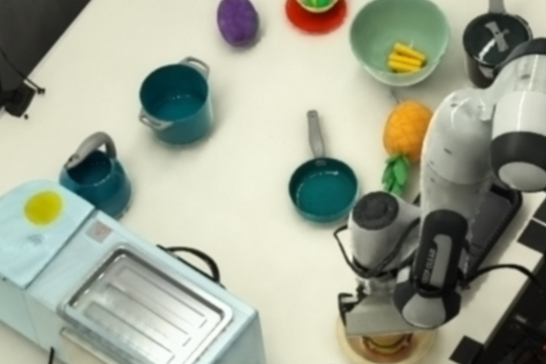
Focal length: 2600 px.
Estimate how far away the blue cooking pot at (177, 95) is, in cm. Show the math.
Actual size: about 13.3 cm
Edge pixels: (171, 64), (177, 145)
Size in the image = sqrt((177 - 171)^2 + (145 - 64)^2) = 81 px
Depth = focal length * actual size / size in the image = 2600 * 13.3 / 81 = 426.9 cm
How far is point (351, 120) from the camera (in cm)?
429.0
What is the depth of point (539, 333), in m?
3.978
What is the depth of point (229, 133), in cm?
428.9
